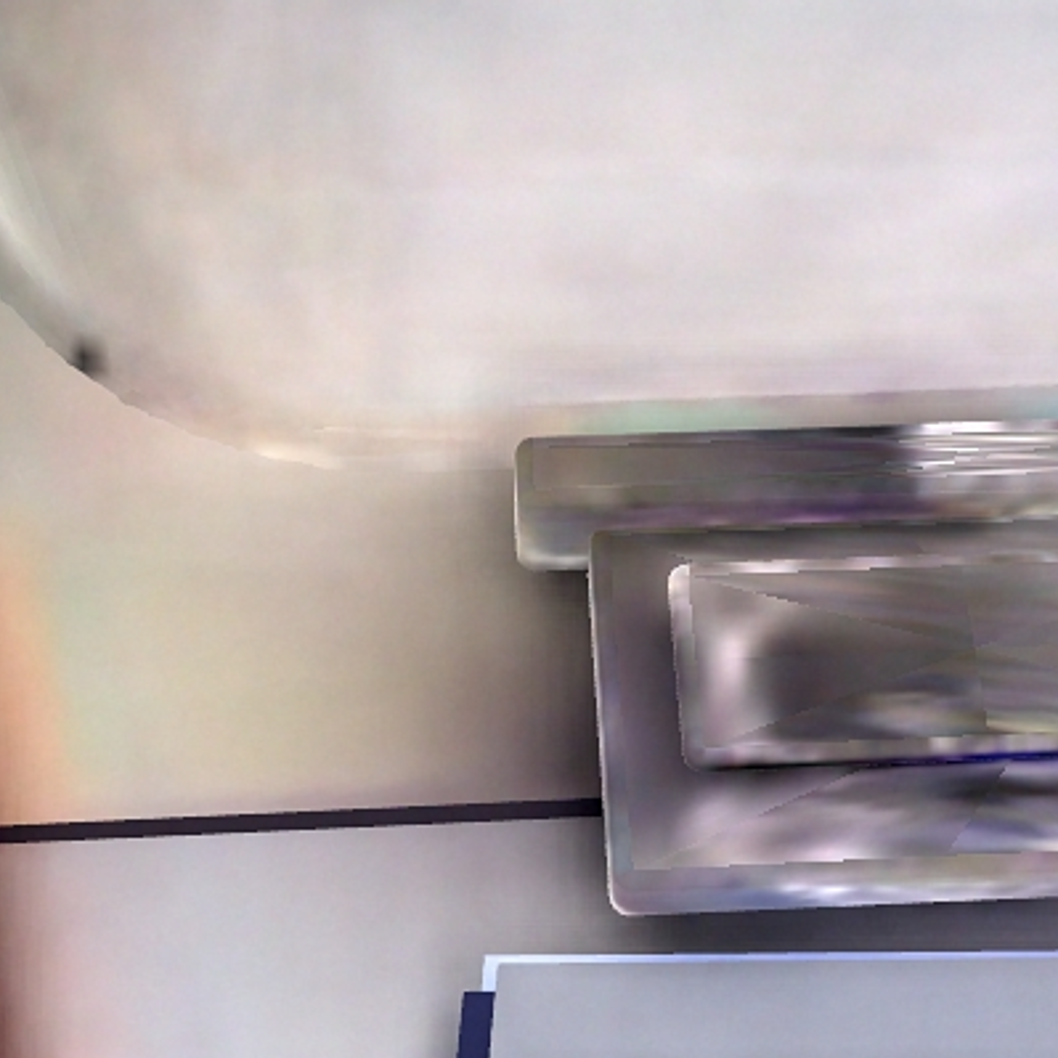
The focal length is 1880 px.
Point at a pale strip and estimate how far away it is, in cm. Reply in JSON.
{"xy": [833, 955], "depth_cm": 14.6}
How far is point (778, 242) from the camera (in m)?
0.14
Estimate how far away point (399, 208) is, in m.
0.14
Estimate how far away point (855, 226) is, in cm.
14.3
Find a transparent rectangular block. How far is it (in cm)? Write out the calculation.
Pixel: (987, 738)
Opposite edges: (921, 424), (937, 901)
Apparent size = √((937 - 921)² + (901 - 424)²) = 477 px
Actual size ≈ 3.8 cm
Depth = focal length × actual size / apparent size = 1880 × 3.8 / 477 = 15.0 cm
